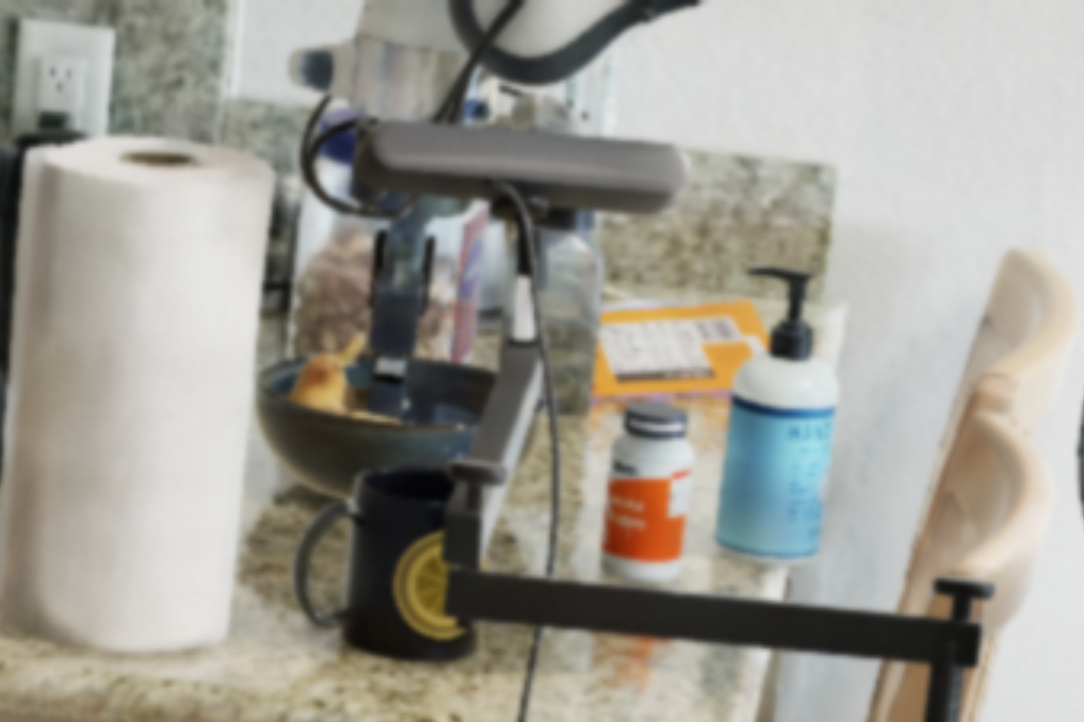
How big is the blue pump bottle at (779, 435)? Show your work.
Physical span: about 13.1 cm
Edge pixels: (763, 564), (789, 361)
Span in pixels = sqrt((789 - 763)^2 + (564 - 361)^2) = 205 px
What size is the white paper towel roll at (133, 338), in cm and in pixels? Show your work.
Physical span: about 30.4 cm
Edge pixels: (105, 651), (152, 137)
Span in pixels = sqrt((152 - 105)^2 + (651 - 137)^2) = 516 px
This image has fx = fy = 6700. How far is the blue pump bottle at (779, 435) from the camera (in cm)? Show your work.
Distance from the camera = focal length * physical span / span in pixels = 6700 * 13.1 / 205 = 428.1 cm
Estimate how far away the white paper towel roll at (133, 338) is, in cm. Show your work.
Distance from the camera = focal length * physical span / span in pixels = 6700 * 30.4 / 516 = 394.7 cm
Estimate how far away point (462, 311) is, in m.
4.609
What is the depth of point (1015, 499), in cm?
417.0
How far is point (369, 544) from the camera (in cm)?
395.2
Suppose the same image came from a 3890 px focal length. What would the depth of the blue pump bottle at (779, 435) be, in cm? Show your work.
Distance from the camera = focal length * physical span / span in pixels = 3890 * 13.1 / 205 = 248.6 cm
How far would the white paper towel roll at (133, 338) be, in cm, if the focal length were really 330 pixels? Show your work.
Distance from the camera = focal length * physical span / span in pixels = 330 * 30.4 / 516 = 19.4 cm
